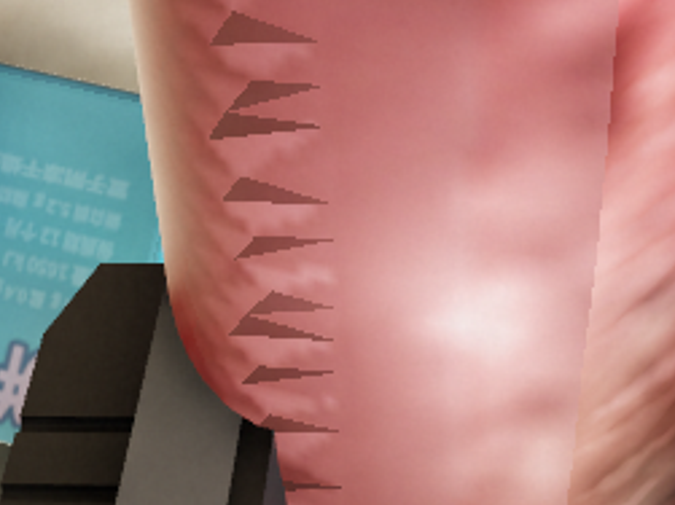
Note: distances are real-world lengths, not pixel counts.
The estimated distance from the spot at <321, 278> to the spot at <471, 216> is 0.7 cm.
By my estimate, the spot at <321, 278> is 7.2 cm from the camera.
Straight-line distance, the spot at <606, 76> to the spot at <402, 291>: 1.3 cm.
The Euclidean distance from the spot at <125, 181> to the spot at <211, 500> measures 20.4 cm.
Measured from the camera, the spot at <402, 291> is 7.3 cm away.
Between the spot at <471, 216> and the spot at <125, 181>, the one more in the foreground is the spot at <471, 216>.
